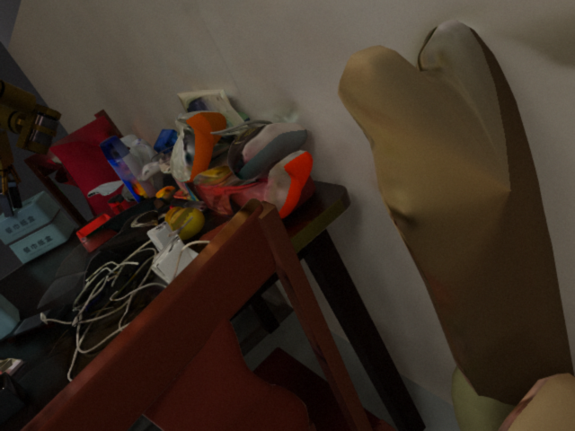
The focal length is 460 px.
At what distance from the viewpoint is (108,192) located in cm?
134.4

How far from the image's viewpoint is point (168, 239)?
2.917 ft

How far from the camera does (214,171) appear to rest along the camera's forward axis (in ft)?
3.204

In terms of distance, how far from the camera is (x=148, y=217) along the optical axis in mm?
1159

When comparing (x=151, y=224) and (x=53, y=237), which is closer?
(x=151, y=224)

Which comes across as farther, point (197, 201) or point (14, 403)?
point (197, 201)

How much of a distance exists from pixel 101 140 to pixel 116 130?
0.080 metres

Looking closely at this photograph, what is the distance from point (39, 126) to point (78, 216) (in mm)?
673

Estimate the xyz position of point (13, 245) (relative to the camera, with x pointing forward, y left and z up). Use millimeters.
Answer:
(1385, 822, -90)

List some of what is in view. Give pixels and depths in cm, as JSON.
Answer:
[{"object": "light blue tissue box", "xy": [45, 213], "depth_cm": 136.7}]

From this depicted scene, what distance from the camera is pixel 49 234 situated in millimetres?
1391

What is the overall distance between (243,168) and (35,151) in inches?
36.04

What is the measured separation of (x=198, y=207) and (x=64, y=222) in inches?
23.52

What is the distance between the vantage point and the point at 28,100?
1370 millimetres

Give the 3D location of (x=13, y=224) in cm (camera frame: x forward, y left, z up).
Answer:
(135.6, 80.5, -2.8)

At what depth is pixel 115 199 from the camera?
1336 mm

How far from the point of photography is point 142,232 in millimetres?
1084

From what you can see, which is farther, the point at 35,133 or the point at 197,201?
the point at 35,133
